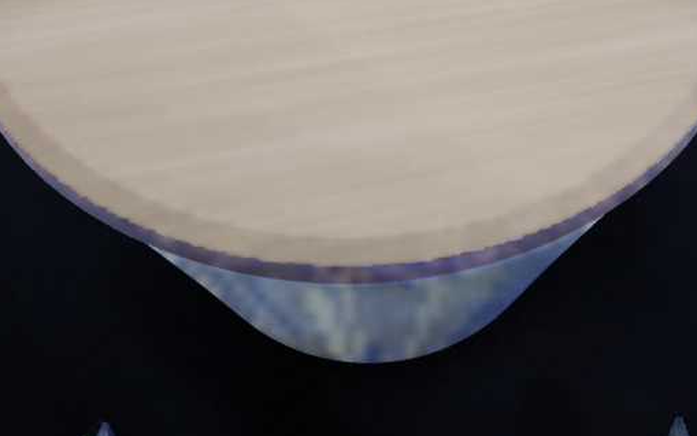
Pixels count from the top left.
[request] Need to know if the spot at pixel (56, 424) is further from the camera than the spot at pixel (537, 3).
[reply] Yes.
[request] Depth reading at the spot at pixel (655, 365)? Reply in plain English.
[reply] It's 141 mm away.
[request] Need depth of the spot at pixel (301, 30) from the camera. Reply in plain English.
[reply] I'd estimate 83 mm.
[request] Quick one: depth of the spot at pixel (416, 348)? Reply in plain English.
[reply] Estimated at 130 mm.
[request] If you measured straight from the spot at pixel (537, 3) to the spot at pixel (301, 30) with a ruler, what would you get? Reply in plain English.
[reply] Somewhere around 28 mm.
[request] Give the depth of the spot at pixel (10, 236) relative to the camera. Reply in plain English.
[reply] It's about 161 mm away.
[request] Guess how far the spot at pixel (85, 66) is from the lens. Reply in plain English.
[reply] 82 mm or so.
